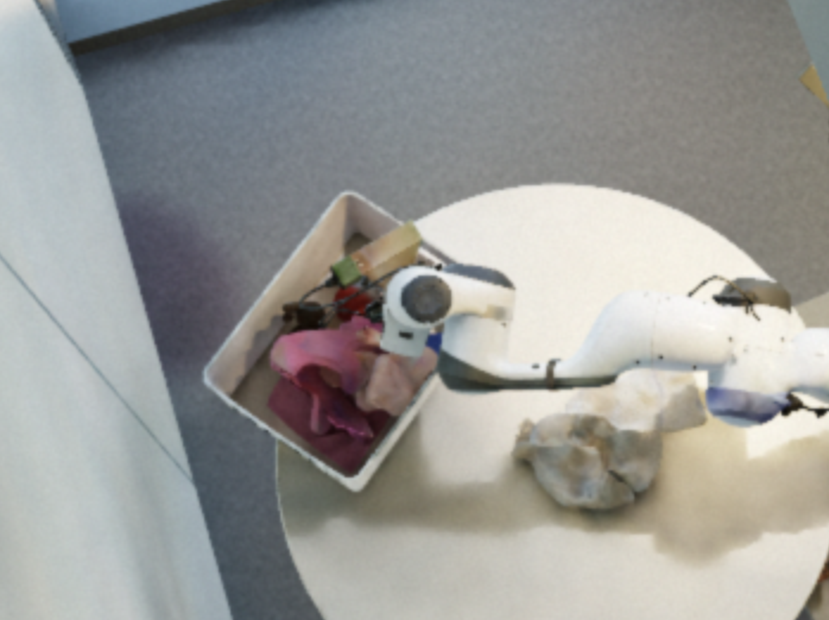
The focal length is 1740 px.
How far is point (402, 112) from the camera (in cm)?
415.4
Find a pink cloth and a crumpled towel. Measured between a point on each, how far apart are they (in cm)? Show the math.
Pink cloth: pixel (336, 438), depth ~ 275.6 cm
Crumpled towel: pixel (568, 443), depth ~ 277.8 cm
Gap across the image ~ 36.8 cm
Depth gap = 277.8 - 275.6 = 2.2 cm
Distance = sqrt(gap across the image**2 + depth gap**2) = sqrt(36.8**2 + 2.2**2) = 36.9 cm
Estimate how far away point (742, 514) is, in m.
2.80
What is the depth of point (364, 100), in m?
4.16
